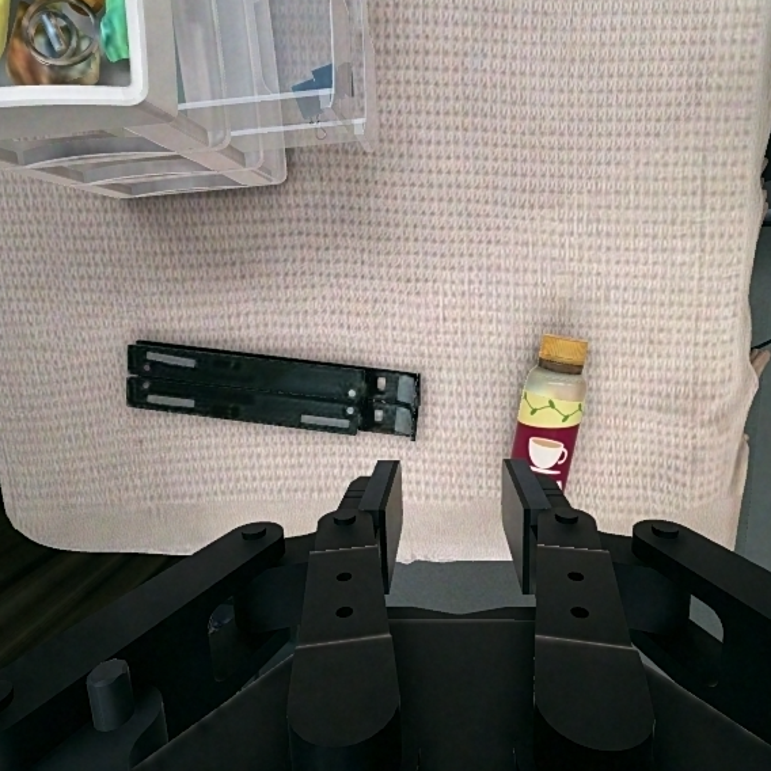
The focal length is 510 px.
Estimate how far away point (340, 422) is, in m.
0.473
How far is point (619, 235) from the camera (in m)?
0.445
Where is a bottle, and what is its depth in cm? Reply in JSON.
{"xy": [549, 388], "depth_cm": 42.1}
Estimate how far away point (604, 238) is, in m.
0.446
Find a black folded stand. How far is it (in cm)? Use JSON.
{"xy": [253, 397], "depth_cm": 47.3}
